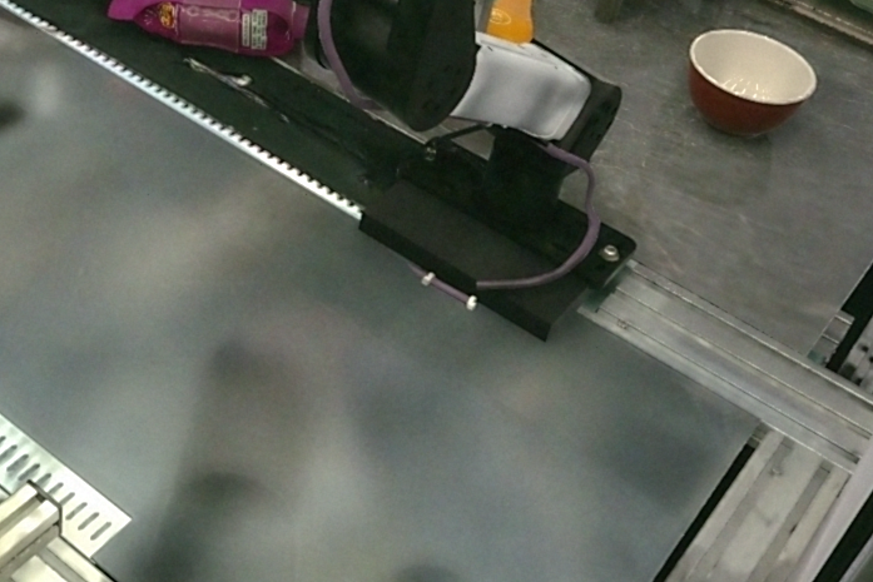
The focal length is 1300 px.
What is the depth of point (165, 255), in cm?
102.9
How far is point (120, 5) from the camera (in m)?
1.25
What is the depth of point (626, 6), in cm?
140.1
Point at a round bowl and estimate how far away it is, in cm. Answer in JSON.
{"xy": [757, 86], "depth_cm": 127.3}
